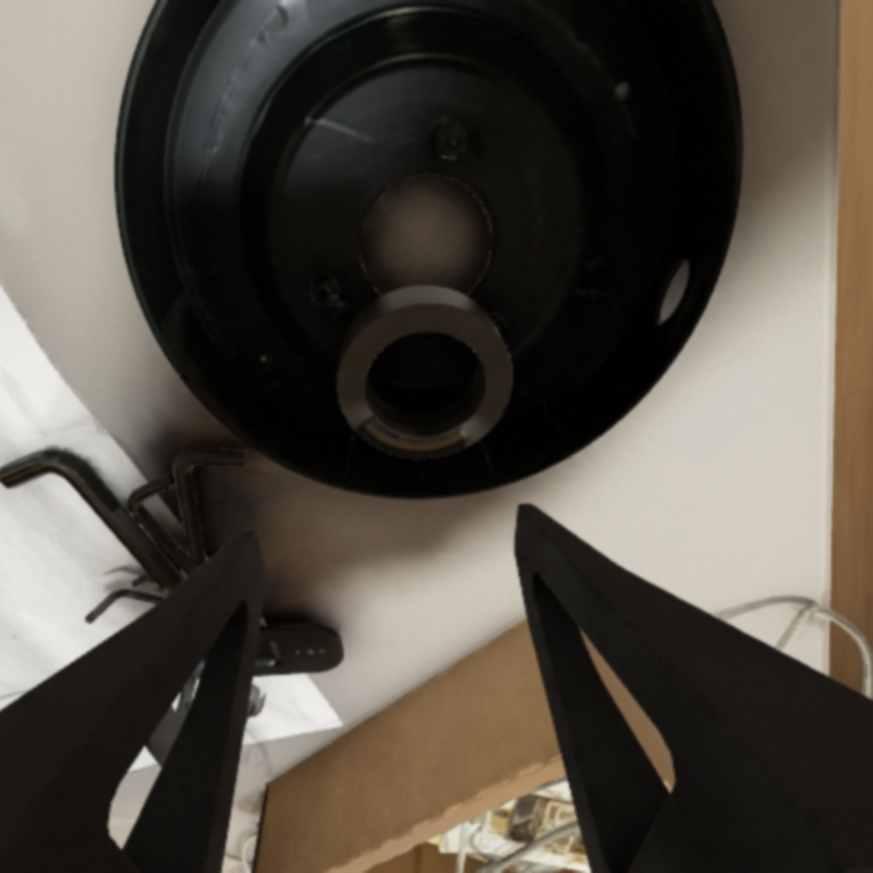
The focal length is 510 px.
Input: I need to know whether the surface at (664, 353) is less than 2 in from the hand's fingertips.
Output: no
Input: How far ahead of the fingertips is the black metal bracket at (301, 642), measured along the gripper's pointing direction, in inches?
Output: 2.6
Input: How much do the fingers need to go left or right to get in line with the black metal bracket at (301, 642), in inches? Count right as positive.
Output: -1.6
Input: Which way must you shift to be aligned with the surface at (264, 837): left or right?
Output: left
Input: Quick one: lateral offset from the jaws to the cable at (848, 628), in inches? Use signs: + is right.
Output: 9.5
